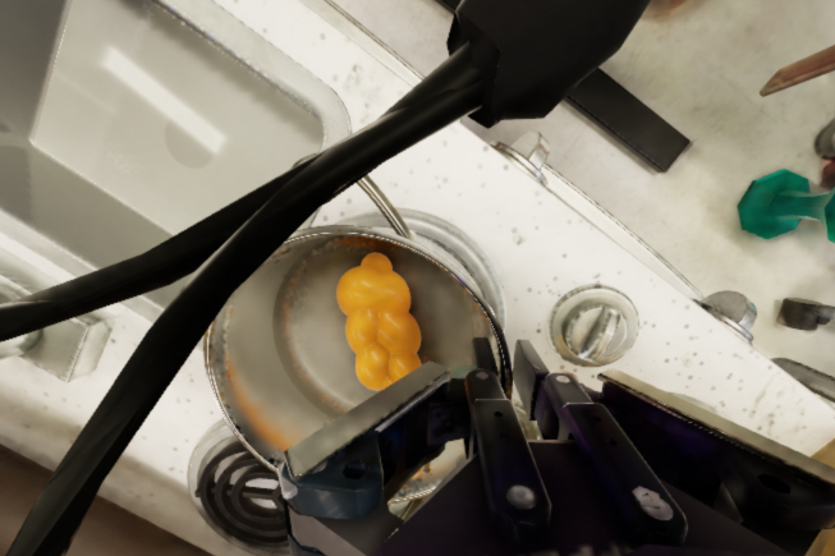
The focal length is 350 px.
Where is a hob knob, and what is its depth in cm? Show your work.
Position in the image: (597, 332)
Edge pixels: (574, 353), (618, 310)
Size in the image = sqrt((618 - 574)**2 + (353 - 310)**2) = 62 px
Actual size ~ 3.5 cm
Depth = focal length * actual size / size in the image = 350 * 3.5 / 62 = 19.8 cm
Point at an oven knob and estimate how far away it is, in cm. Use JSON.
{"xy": [734, 301], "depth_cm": 25.4}
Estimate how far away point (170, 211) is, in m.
0.27
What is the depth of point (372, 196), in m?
0.13
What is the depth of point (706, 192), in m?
0.71
